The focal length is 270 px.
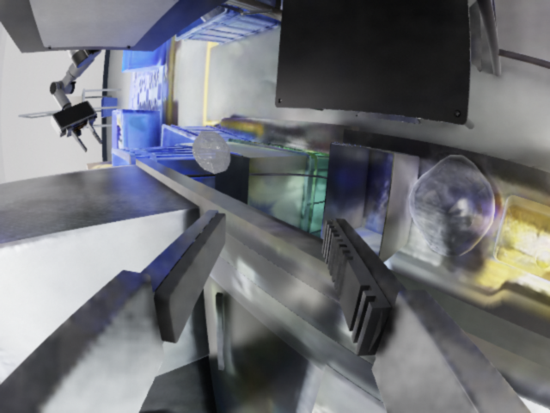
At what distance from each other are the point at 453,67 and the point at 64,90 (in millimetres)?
1182

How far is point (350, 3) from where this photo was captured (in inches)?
18.82

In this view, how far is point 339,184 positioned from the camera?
0.700 meters

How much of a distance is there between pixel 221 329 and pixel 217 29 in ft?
4.564

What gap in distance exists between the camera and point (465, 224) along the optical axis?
46.7 centimetres

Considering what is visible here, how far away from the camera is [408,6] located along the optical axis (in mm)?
385

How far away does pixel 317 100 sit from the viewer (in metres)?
0.606

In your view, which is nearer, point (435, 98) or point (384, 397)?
point (384, 397)

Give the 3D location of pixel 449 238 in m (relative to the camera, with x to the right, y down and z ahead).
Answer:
(0.379, 0.070, 0.500)

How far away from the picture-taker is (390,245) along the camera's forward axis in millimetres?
613

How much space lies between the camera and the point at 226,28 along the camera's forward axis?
45.15 inches

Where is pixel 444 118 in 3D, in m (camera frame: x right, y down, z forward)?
(0.301, -0.156, 0.397)

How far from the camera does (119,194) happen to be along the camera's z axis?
254 mm

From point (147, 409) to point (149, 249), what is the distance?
23.4 centimetres

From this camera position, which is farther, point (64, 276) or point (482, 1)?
point (482, 1)

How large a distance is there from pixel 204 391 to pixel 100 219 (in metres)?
0.281

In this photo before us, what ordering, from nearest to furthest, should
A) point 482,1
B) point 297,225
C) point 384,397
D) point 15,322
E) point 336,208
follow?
1. point 384,397
2. point 15,322
3. point 482,1
4. point 336,208
5. point 297,225

